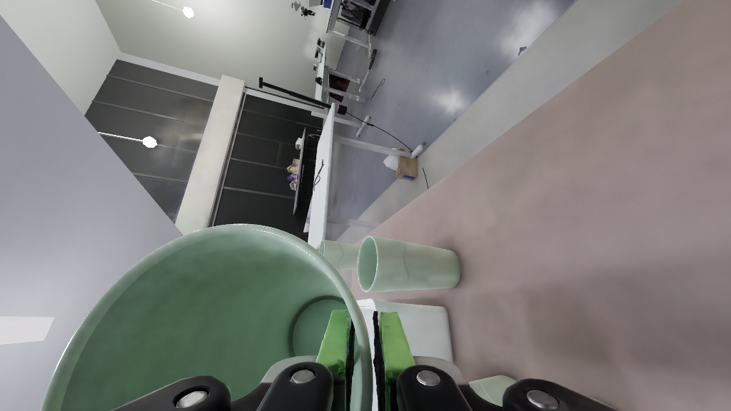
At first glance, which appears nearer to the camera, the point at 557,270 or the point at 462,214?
the point at 557,270

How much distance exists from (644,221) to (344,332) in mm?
300

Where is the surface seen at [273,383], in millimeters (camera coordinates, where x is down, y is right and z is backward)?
(34, -17, -49)

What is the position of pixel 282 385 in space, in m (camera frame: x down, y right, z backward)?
(0.033, -0.015, -0.048)

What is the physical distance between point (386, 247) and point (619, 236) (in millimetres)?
257

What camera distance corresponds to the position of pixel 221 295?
0.122 meters

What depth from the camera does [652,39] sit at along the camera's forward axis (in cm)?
24.2

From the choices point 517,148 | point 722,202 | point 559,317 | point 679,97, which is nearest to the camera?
point 722,202

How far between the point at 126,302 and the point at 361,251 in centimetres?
37.5

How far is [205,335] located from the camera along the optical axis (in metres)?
0.122

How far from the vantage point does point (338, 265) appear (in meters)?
0.735

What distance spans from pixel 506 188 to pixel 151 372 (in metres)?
0.406

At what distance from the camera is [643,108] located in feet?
0.793

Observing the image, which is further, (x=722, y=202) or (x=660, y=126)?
(x=660, y=126)

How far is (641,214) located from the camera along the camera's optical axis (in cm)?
23.3

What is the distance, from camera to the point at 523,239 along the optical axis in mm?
336

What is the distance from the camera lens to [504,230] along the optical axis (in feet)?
1.200

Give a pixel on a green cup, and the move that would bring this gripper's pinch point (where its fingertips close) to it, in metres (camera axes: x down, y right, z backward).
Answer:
(432, 264), offset (0.043, 0.107, -0.316)
